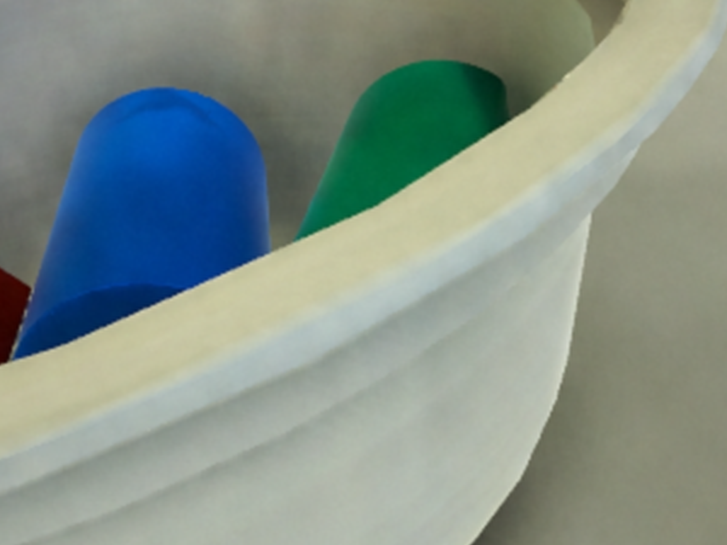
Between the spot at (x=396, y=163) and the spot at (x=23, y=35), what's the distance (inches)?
3.5 inches.

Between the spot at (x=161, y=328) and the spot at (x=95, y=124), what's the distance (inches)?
4.3 inches.

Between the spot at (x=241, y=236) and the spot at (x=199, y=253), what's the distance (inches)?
0.5 inches.

